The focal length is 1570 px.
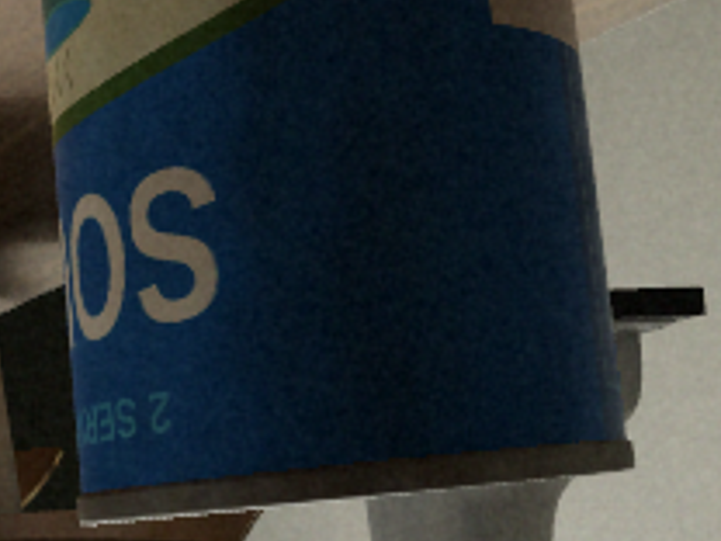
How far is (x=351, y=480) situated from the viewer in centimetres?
15.6

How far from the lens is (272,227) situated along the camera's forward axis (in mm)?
160

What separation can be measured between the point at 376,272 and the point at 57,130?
47 mm

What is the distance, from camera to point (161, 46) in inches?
6.55

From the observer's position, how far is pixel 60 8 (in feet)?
0.588

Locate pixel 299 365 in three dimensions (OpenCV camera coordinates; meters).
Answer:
(-0.006, 0.010, 0.158)

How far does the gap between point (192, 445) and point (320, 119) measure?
0.036 metres

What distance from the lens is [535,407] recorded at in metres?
0.164

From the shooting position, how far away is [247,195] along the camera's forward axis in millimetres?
161

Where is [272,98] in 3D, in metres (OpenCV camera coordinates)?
(-0.009, -0.018, 0.162)

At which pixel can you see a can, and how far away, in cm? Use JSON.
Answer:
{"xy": [396, 98], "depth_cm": 16.3}

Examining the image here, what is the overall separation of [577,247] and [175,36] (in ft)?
0.162

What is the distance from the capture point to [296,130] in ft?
0.529

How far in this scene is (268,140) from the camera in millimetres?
161

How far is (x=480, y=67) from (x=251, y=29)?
25 mm
